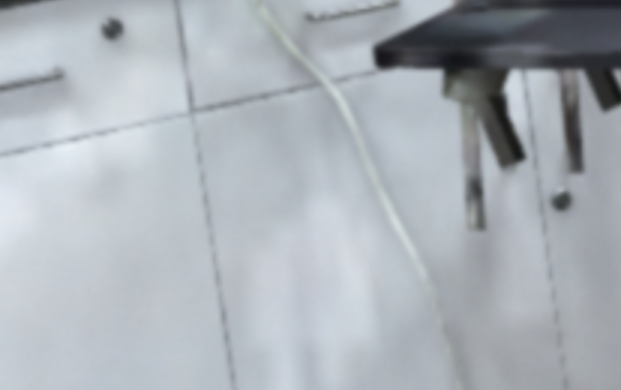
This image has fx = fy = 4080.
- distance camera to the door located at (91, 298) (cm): 449
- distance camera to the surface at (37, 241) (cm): 445
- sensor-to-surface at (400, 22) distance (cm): 456
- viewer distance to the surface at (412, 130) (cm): 459
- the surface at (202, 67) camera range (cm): 448
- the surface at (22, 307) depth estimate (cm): 446
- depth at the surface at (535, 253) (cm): 467
